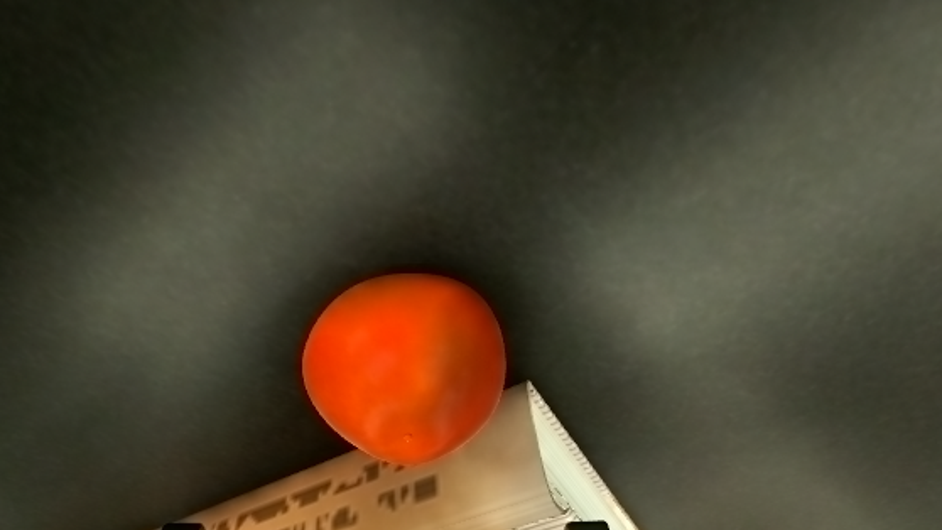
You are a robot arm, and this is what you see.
### how far sideways is the red toy tomato from the tool tip
Measure in inches.
left 0.1 in

### You're trying to reach the point at 878,118. Move left or right?
right

### The point at 878,118: still ahead of the fingertips after they advance 0.99 in in the direction they face?
yep

